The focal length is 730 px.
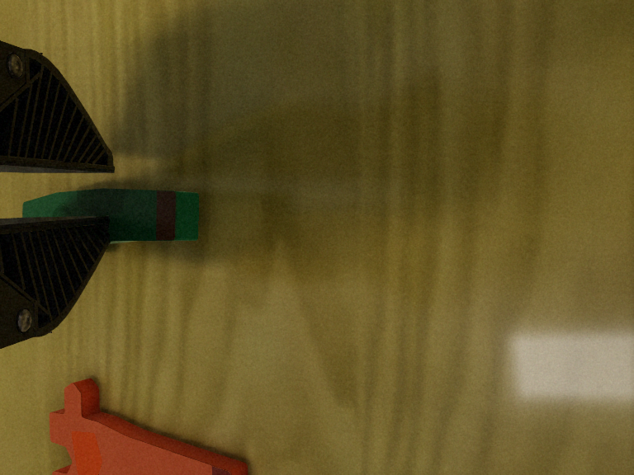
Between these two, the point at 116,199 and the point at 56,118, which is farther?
the point at 116,199

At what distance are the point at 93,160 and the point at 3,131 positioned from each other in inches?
1.42

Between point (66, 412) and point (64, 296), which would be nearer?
point (64, 296)

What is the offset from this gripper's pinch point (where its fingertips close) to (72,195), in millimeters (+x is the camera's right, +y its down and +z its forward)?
(-2, -6, 6)

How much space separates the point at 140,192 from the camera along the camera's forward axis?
0.594 feet

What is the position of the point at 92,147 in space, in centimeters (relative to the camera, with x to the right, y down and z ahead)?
(-5.6, -2.3, 18.2)

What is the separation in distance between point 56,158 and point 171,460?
0.293ft

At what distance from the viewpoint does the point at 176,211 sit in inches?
6.78

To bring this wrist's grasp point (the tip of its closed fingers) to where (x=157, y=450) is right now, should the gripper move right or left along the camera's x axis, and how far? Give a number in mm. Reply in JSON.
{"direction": "right", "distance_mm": 21}

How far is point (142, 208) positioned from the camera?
18.1 cm

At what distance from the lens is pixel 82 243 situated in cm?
17.5

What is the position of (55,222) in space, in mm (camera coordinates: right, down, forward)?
(-58, -3, 163)

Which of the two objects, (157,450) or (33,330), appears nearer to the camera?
(33,330)

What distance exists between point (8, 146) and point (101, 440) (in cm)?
10.5

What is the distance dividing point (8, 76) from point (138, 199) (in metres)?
0.046

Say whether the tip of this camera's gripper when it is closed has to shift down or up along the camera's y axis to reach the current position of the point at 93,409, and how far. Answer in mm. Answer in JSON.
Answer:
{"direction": "down", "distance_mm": 58}

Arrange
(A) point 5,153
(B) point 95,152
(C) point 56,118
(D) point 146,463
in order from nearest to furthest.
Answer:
1. (A) point 5,153
2. (C) point 56,118
3. (B) point 95,152
4. (D) point 146,463

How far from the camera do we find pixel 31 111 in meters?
0.154

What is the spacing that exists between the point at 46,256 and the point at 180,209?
0.104 ft

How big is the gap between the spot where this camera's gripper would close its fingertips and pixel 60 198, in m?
0.013

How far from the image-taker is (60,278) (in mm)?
168

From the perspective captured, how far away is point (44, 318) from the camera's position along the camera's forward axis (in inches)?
6.32

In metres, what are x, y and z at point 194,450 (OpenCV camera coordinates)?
(-0.034, 0.059, 0.202)

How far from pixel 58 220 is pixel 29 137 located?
2.1 cm

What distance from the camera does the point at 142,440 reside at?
207 mm

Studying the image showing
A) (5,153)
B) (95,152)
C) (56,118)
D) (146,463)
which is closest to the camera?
(5,153)

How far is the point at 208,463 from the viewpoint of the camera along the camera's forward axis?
0.194 m
